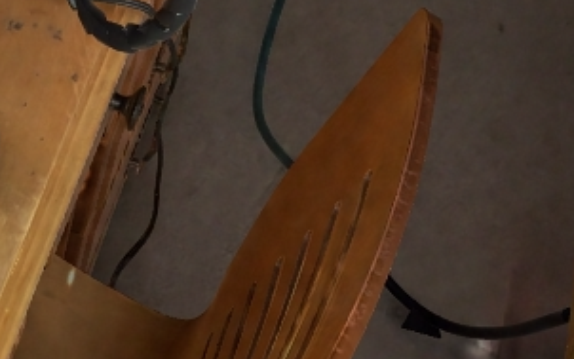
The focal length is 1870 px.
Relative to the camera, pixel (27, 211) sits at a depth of 1.04 meters.
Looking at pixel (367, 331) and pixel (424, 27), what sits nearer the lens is pixel (424, 27).
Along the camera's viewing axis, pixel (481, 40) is 2.11 meters out.
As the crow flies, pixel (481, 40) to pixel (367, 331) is 0.41 meters.
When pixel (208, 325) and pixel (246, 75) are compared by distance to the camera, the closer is pixel (208, 325).
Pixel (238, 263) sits 1.31 meters from the camera.
